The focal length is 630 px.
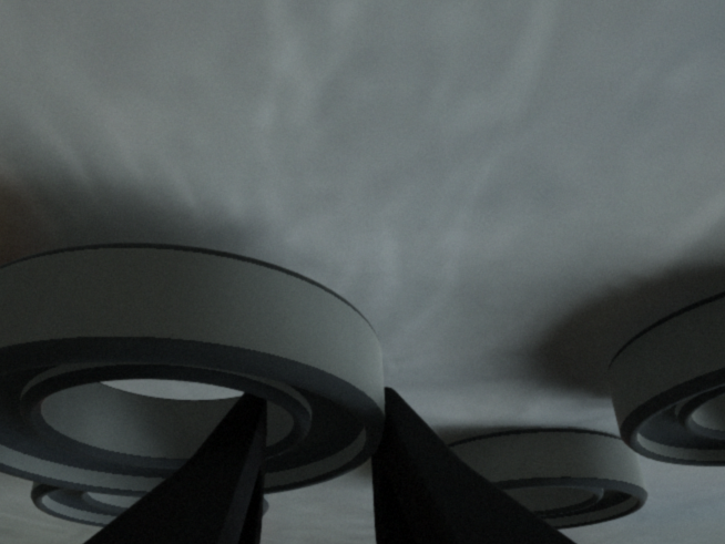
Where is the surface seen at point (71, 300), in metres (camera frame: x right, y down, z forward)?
(-0.037, 0.004, 0.078)

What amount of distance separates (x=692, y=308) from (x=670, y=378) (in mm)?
14

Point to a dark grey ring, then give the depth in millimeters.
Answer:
[299, 351], 84 millimeters

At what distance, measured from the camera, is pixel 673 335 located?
0.417 feet

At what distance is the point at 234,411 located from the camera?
0.099 metres

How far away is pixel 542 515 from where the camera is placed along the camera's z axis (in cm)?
22.9

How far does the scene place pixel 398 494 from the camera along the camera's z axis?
9.2cm

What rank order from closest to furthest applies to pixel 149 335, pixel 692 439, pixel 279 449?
pixel 149 335
pixel 279 449
pixel 692 439

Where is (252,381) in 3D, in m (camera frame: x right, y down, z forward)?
(-0.017, 0.016, 0.093)

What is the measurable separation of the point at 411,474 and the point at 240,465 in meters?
0.023

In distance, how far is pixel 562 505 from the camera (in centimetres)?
22.5

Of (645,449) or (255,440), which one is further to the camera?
(645,449)

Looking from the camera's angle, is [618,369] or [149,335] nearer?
[149,335]

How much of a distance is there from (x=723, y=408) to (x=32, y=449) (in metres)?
0.159

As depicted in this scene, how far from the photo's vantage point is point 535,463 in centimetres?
18.3

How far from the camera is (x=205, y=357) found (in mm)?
78

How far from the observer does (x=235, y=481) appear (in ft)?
0.248

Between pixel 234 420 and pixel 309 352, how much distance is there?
19 mm
